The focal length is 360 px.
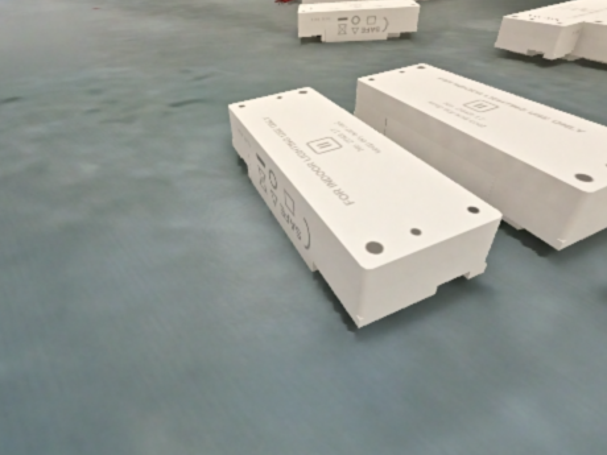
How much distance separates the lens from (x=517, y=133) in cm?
11.4

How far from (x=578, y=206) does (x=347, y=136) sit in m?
0.061

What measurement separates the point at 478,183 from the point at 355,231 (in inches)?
2.30

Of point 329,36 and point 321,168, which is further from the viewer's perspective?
point 329,36

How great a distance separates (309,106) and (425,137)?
4.4cm

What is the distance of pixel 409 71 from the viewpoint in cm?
15.7

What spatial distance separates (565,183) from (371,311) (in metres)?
0.059

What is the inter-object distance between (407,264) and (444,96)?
8.6 centimetres

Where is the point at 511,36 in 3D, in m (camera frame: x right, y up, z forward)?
(0.133, 0.124, 0.229)

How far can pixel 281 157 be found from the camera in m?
0.106

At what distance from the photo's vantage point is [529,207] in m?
0.107

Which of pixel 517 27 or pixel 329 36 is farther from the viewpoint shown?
pixel 329 36

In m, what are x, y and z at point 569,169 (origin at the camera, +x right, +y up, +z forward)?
(0.068, 0.016, 0.099)

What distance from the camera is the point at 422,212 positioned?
0.286ft

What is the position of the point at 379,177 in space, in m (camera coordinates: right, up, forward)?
(0.020, 0.014, 0.098)

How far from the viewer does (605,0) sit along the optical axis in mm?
249

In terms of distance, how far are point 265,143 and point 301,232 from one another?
32mm

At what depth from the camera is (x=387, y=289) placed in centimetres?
8.2

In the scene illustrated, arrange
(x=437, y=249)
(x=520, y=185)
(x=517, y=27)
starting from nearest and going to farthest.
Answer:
(x=437, y=249), (x=520, y=185), (x=517, y=27)

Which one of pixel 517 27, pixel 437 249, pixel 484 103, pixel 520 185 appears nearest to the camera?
pixel 437 249

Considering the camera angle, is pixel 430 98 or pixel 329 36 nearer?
pixel 430 98

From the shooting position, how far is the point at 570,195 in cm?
9.6

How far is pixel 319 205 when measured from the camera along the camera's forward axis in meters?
0.089
